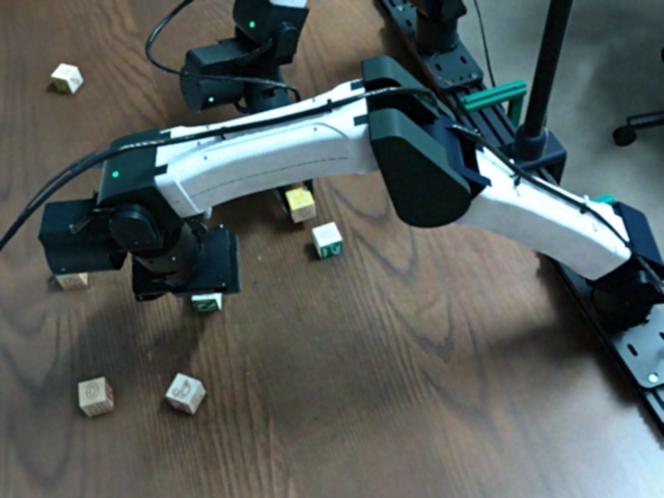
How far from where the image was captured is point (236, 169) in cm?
60.8

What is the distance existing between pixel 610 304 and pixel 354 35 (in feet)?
2.06

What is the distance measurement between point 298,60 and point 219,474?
26.16 inches

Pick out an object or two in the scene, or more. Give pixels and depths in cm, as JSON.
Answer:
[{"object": "block", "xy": [300, 204], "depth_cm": 95.5}]

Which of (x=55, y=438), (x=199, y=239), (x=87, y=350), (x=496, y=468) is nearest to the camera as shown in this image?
(x=199, y=239)

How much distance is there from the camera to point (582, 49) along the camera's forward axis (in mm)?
2238

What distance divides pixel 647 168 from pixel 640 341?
1270mm

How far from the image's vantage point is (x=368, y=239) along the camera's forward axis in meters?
0.98

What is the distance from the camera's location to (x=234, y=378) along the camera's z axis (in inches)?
34.56

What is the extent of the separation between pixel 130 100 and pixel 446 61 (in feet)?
1.60

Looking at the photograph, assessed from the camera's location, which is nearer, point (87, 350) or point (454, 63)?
point (87, 350)

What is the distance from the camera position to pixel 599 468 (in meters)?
0.79

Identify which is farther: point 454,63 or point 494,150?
point 454,63

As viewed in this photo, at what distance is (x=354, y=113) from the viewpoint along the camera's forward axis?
0.58 metres

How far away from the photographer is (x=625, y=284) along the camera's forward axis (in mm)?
741

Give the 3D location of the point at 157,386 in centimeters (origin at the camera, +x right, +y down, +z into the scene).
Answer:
(-20.4, 16.1, 87.9)

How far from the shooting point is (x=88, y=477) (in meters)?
0.82

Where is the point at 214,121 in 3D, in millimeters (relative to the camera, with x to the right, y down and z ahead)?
(-176, -190, 1125)
